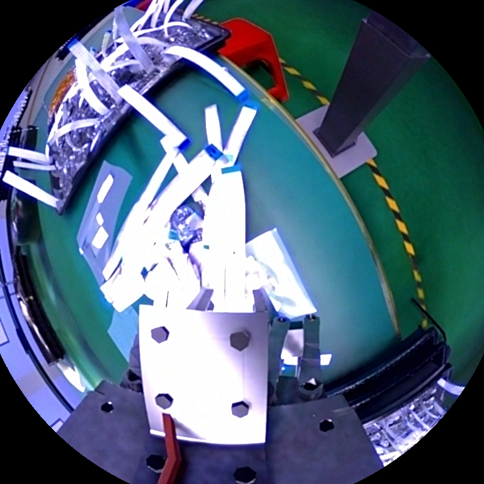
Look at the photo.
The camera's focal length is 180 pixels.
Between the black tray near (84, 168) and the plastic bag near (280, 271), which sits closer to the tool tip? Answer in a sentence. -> The plastic bag is the nearer one.
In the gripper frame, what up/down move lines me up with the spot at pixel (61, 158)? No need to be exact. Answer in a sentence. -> Shift 9in up.
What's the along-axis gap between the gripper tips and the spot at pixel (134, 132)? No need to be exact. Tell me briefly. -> About 2in.
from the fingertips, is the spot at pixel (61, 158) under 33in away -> yes
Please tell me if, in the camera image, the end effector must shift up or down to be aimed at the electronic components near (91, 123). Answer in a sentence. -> Move the hand up.
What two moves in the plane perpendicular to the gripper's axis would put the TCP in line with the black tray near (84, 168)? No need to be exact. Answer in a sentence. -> Go 9in left and 6in up.
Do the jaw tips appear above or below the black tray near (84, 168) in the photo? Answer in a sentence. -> In the photo, the jaw tips are below the black tray near (84, 168).
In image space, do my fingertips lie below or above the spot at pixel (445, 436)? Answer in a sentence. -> In the camera image, the fingertips are above the spot at pixel (445, 436).
